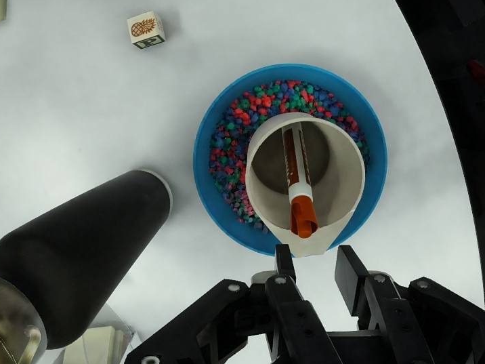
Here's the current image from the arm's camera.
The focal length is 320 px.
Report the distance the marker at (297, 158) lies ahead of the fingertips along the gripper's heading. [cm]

8.7 centimetres

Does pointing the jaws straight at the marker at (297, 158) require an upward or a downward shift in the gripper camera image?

up

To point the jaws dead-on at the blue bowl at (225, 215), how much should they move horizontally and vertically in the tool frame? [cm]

5.9 centimetres left and 1.7 centimetres down

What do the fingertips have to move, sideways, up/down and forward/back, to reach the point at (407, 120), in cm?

14.2 centimetres right, 8.1 centimetres up and 19.3 centimetres forward

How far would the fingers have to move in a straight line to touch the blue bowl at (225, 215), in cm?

14.6 centimetres

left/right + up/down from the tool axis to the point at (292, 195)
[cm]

0.6 centimetres left and 2.1 centimetres up

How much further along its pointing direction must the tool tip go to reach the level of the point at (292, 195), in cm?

6.1 centimetres

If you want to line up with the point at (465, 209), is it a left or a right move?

right

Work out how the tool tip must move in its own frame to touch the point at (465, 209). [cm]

24.7 centimetres right, 2.2 centimetres down and 19.4 centimetres forward

